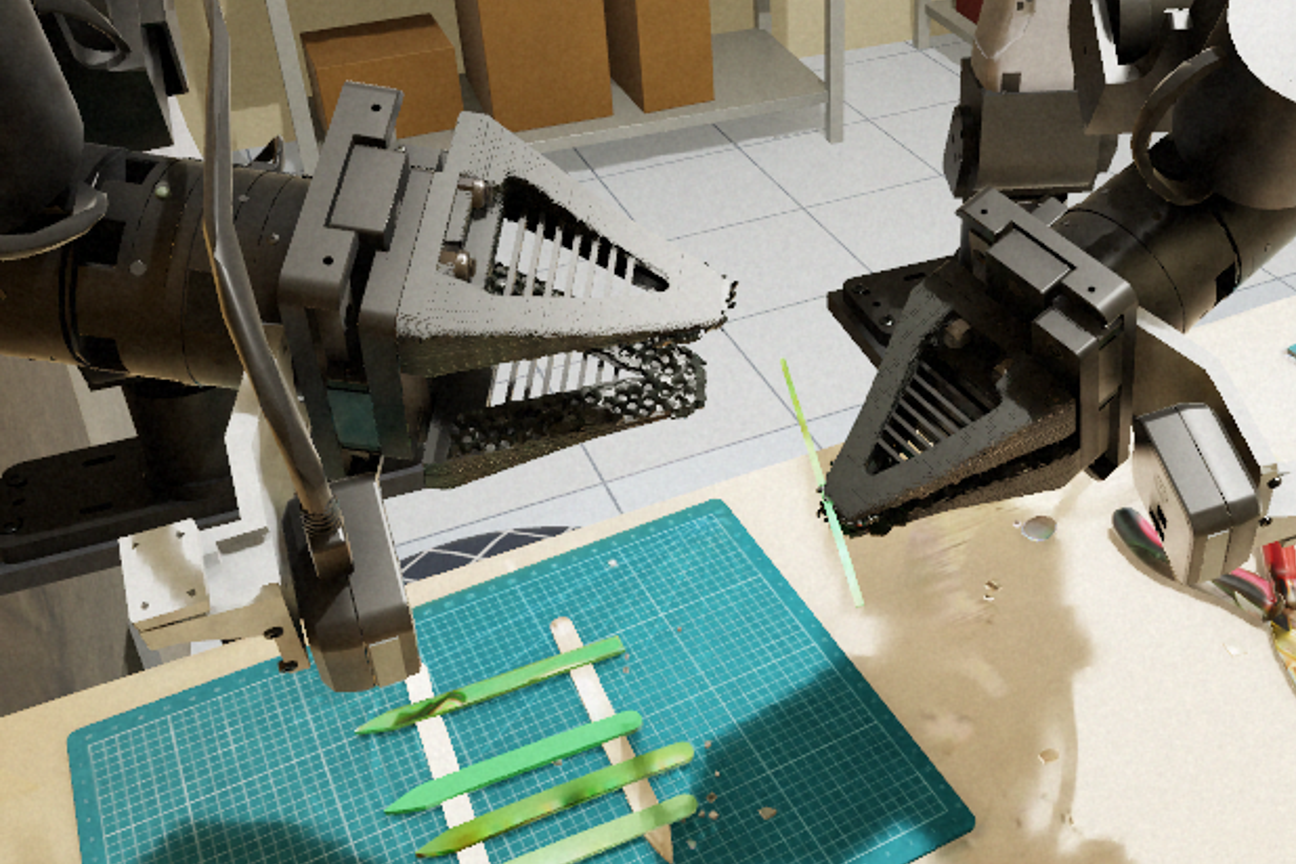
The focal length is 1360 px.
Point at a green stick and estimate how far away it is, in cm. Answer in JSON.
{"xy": [504, 686], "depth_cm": 56.4}
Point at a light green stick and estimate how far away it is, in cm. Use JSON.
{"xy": [571, 854], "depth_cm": 49.4}
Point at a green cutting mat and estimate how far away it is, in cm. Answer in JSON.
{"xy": [865, 795], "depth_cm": 52.0}
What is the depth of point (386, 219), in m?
0.31
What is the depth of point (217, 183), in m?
0.28
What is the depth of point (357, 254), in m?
0.32
